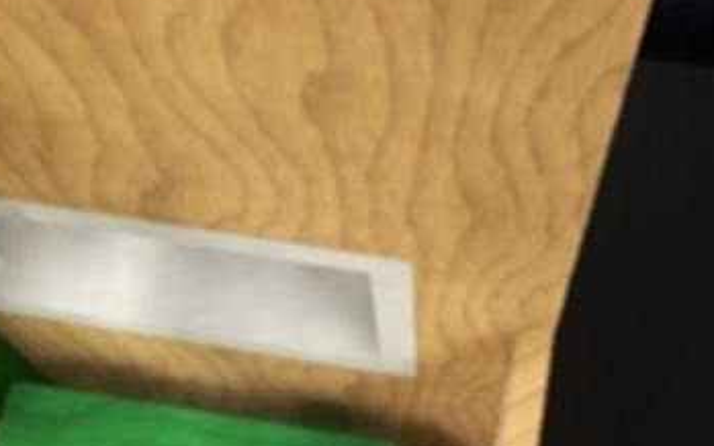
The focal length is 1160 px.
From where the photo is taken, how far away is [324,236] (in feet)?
0.594

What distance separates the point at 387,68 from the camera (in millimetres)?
133

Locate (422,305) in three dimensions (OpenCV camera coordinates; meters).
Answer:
(0.011, 0.014, 0.200)

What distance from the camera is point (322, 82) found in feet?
0.456

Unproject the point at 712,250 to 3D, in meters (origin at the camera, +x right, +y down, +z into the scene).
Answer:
(0.109, 0.008, 0.348)

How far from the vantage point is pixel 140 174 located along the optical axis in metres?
0.174

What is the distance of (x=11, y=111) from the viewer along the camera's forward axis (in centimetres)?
16.3

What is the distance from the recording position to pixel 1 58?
150mm

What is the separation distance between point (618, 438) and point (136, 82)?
0.720ft

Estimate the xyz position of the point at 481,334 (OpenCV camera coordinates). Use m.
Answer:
(0.023, 0.020, 0.208)

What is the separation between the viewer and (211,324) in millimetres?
240

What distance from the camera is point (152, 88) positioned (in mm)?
149

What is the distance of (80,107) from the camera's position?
0.517 ft

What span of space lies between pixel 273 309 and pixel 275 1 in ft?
0.402
